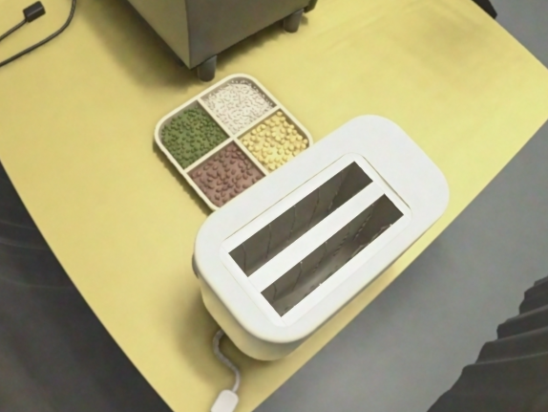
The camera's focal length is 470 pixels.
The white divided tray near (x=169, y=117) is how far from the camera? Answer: 575 mm
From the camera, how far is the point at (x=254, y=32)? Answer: 608 mm
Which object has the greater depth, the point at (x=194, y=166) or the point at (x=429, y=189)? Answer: the point at (x=194, y=166)
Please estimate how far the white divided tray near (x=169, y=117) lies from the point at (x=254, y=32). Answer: 165 mm
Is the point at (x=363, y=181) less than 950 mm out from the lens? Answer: yes
